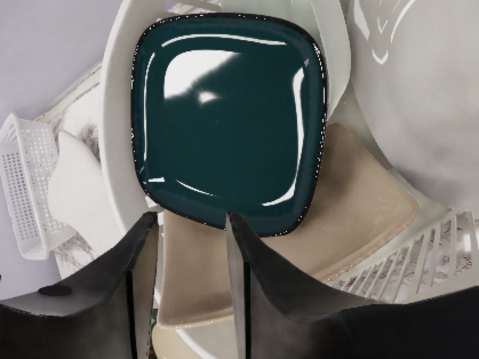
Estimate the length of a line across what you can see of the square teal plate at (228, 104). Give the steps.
Real size: about 19.0 cm
Edges: (221, 229), (234, 12)
Size in pixels = sqrt((234 - 221)^2 + (229 - 12)^2) = 217 px
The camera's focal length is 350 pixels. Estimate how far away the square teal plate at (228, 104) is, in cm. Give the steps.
Distance = focal length * real size / size in pixels = 350 * 19.0 / 217 = 30.6 cm
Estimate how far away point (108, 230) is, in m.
0.583
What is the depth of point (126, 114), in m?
0.346
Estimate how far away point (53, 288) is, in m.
0.070
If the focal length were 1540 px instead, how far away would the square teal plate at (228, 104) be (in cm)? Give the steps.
Distance = focal length * real size / size in pixels = 1540 * 19.0 / 217 = 134.8 cm
